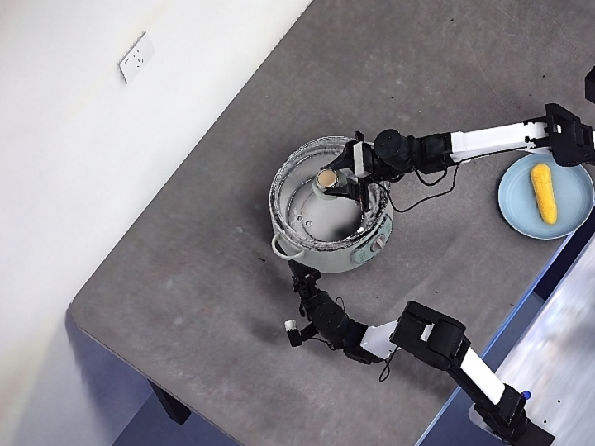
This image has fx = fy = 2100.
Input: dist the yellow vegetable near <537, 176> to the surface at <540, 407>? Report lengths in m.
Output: 0.49 meters.
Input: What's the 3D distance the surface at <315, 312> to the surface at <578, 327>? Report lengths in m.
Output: 0.56 meters.
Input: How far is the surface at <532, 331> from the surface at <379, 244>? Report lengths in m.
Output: 0.35 meters.
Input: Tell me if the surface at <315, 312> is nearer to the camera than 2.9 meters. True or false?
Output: False.
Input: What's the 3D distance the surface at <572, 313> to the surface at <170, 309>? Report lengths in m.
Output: 0.82 meters.
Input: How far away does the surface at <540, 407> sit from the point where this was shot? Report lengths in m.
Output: 4.17 meters.
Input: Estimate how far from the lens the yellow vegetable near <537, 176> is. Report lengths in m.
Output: 4.32 meters.
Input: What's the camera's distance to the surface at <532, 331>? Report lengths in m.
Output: 4.24 meters.
